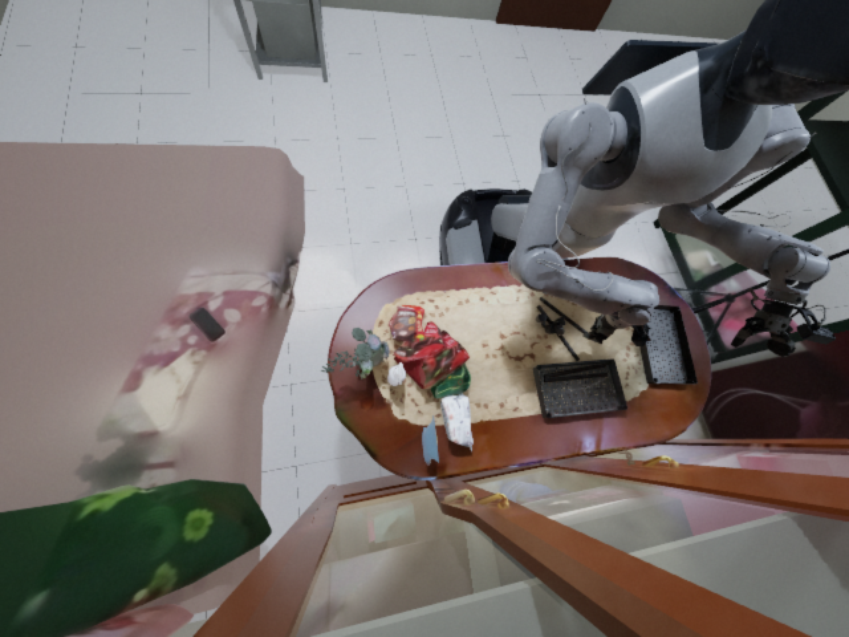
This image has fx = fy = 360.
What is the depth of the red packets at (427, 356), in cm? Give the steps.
Real span: about 17.6 cm
Edges: (409, 375), (450, 336)
Span in the image = sqrt((450 - 409)^2 + (375 - 336)^2) = 57 px
Distance = focal length * real span / span in the image = 360 * 17.6 / 57 = 111.2 cm
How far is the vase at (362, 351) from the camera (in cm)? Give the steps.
Real span: about 10.9 cm
Edges: (350, 367), (376, 335)
Span in the image = sqrt((376 - 350)^2 + (367 - 335)^2) = 41 px
Distance = focal length * real span / span in the image = 360 * 10.9 / 41 = 95.7 cm
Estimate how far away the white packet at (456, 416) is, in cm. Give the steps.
Real span: about 13.6 cm
Edges: (454, 395), (459, 444)
Span in the image = sqrt((459 - 454)^2 + (444 - 395)^2) = 49 px
Distance = focal length * real span / span in the image = 360 * 13.6 / 49 = 99.9 cm
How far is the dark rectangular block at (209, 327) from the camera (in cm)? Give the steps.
Real span: about 15.8 cm
Edges: (194, 312), (220, 337)
Span in the image = sqrt((220 - 194)^2 + (337 - 312)^2) = 36 px
Distance = focal length * real span / span in the image = 360 * 15.8 / 36 = 158.0 cm
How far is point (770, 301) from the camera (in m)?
0.94
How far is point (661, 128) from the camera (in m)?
0.70
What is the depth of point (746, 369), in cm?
167.8
